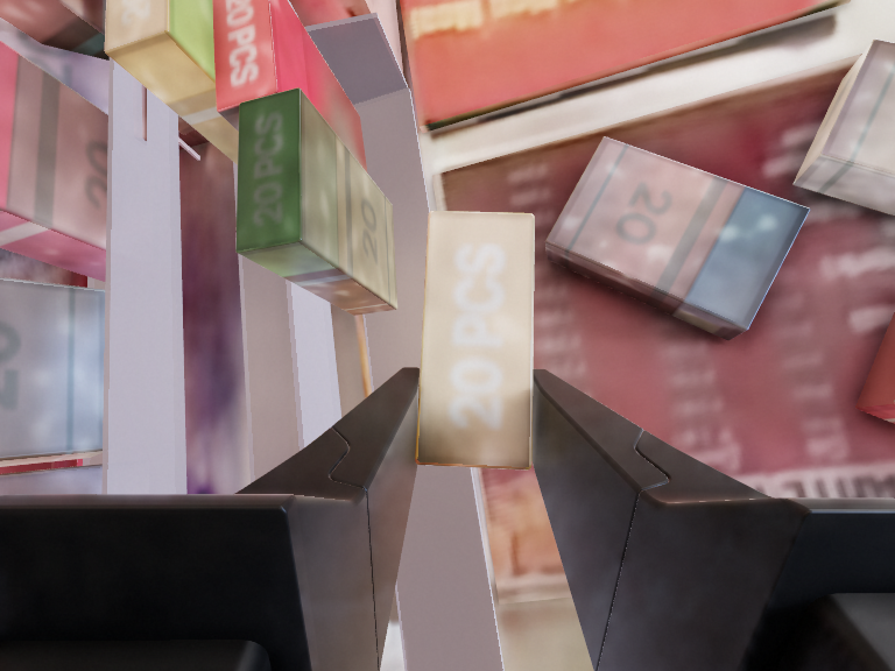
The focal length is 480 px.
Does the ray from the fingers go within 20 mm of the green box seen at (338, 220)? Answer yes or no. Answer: no
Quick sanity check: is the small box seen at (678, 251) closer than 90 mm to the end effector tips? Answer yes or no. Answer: no
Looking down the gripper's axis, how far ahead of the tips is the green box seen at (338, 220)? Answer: About 78 mm.
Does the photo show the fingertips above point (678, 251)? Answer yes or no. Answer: No.
